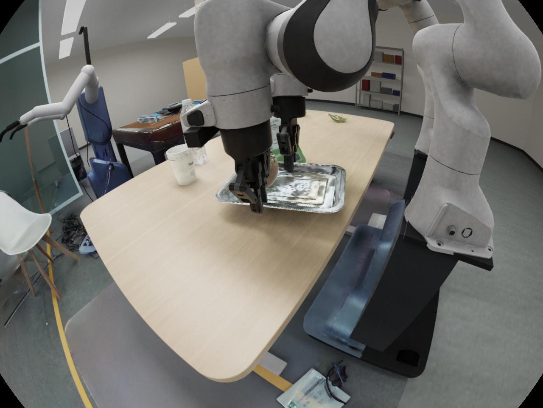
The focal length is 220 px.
Of pixel column 373, row 20 and pixel column 266, row 285, the one nearer the lens is pixel column 373, row 20.
From the lens, pixel column 296, row 99 is about 425 mm away.
The z-distance from the camera to pixel column 407, row 331 is 743 mm.
Pixel column 270, row 371 is at a depth of 734 mm.
Comparing how far pixel column 287, row 271 and pixel column 220, row 9 are from the camera, the farther is pixel column 287, row 271.
